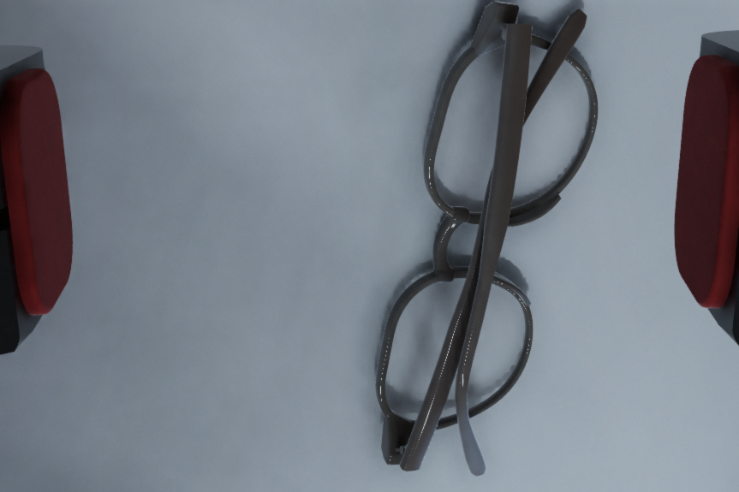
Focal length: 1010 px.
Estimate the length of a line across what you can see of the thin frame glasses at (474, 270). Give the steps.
Physical span ≈ 12.6 cm
Endpoints: (426, 453), (537, 36)
Span in the image = √((537 − 426)² + (453 − 36)²) = 432 px
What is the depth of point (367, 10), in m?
0.266
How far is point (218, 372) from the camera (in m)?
0.303
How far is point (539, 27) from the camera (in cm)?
28.1
